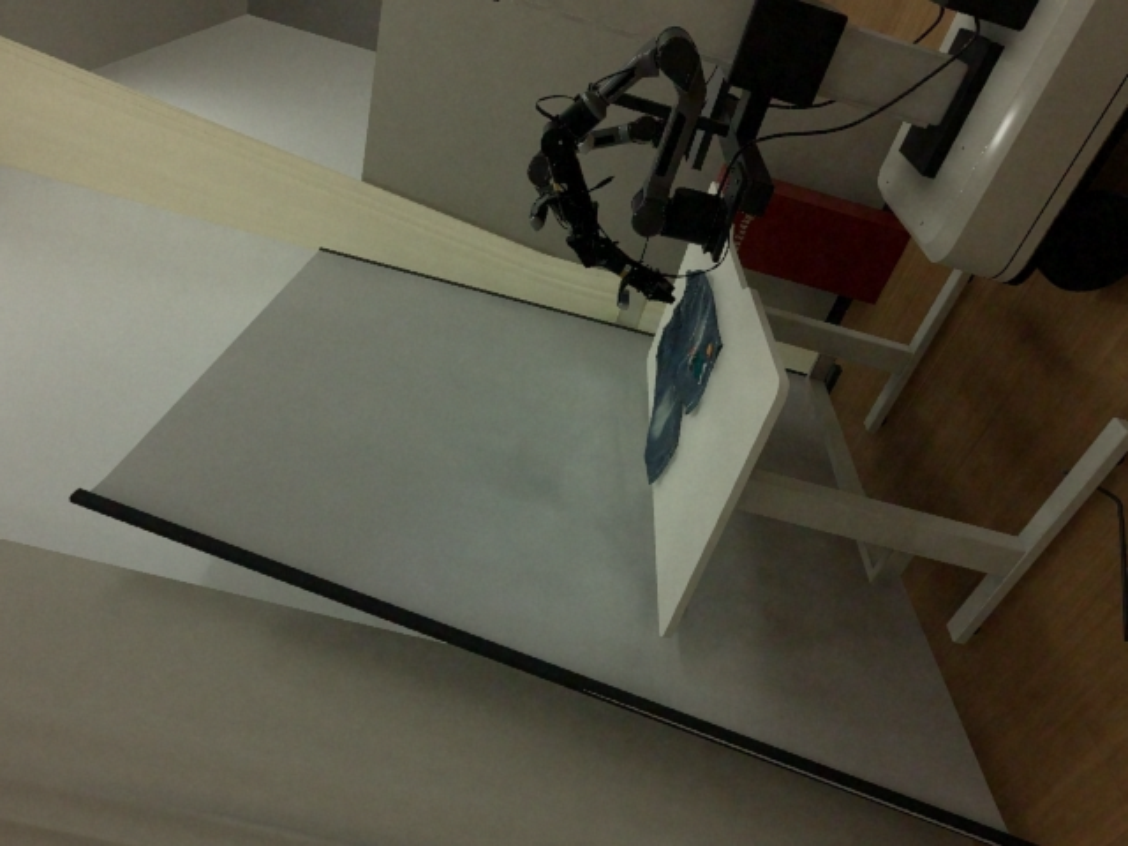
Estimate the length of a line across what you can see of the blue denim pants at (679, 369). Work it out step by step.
Real size ≈ 44.6 cm
Edges: (644, 458), (712, 290)
Size in pixels = sqrt((712 - 644)^2 + (458 - 290)^2) = 181 px
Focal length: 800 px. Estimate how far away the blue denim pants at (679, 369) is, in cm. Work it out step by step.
Depth = focal length * real size / size in pixels = 800 * 44.6 / 181 = 197.1 cm
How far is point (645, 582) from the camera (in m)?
1.784
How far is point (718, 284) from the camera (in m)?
1.882
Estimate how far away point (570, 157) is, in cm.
145.2
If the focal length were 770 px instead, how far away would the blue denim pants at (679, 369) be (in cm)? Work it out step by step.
Depth = focal length * real size / size in pixels = 770 * 44.6 / 181 = 189.7 cm
